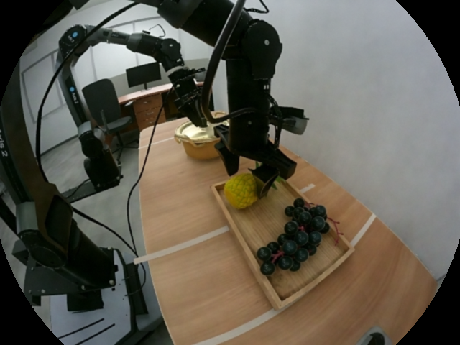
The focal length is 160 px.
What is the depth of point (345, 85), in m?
0.250
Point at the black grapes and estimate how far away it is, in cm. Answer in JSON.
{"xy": [295, 244], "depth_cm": 19.2}
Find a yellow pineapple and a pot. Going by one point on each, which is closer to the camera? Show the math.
Yellow pineapple: pixel (238, 198), depth: about 26.9 cm
Pot: pixel (192, 147), depth: about 43.0 cm
Comparison: 26.9 < 43.0
Closer to the camera: yellow pineapple
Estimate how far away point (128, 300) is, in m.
0.456
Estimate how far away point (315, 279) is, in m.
0.170
